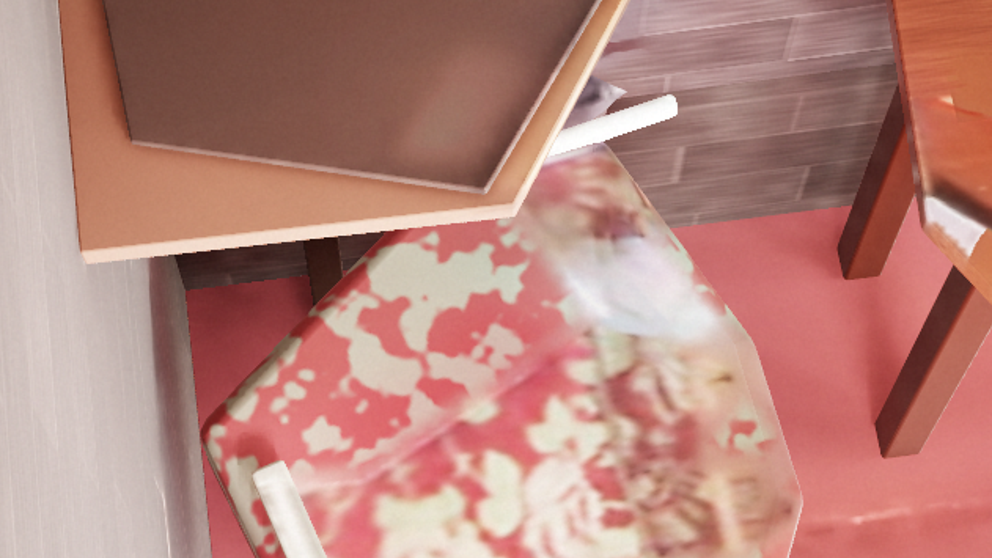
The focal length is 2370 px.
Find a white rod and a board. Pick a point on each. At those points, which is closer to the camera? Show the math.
White rod: pixel (621, 124), depth ≈ 244.7 cm
Board: pixel (448, 74), depth ≈ 190.1 cm
Compare the depths: 190.1 < 244.7
Closer: board
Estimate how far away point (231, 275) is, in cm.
299.4
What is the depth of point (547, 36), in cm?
191.0
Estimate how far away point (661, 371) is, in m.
2.358
